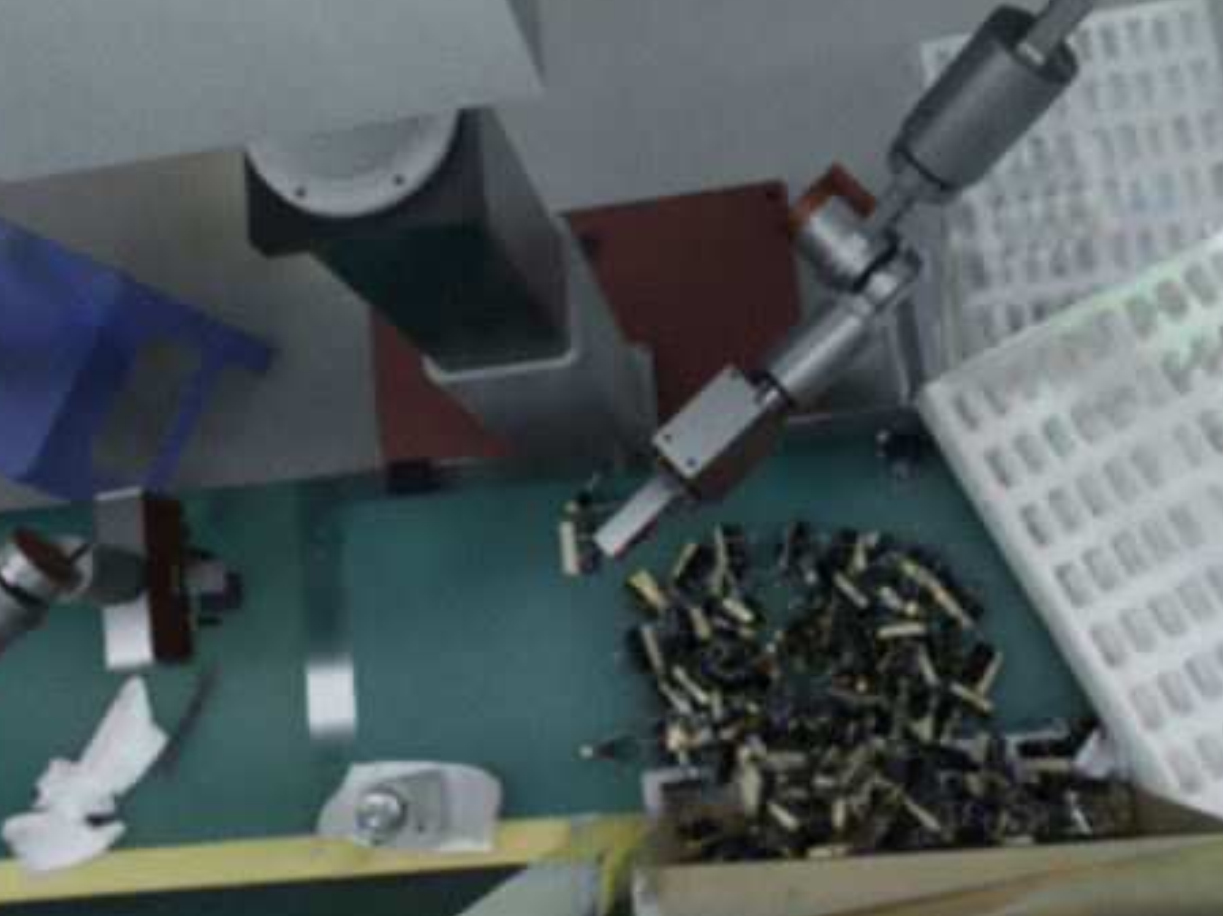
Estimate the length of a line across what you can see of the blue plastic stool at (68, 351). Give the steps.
Actual size ≈ 30.3 cm
Endpoints: (6, 477), (110, 266)
Size in pixels = √((110 - 6)² + (477 - 266)²) = 235 px
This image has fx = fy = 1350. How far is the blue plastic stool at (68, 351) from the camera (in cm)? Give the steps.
Depth = focal length × actual size / size in pixels = 1350 × 30.3 / 235 = 174.1 cm
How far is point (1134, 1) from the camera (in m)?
2.06
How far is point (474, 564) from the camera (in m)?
1.32
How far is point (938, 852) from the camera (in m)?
0.90
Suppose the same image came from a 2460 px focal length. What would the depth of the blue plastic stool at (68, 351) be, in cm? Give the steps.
Depth = focal length × actual size / size in pixels = 2460 × 30.3 / 235 = 317.2 cm
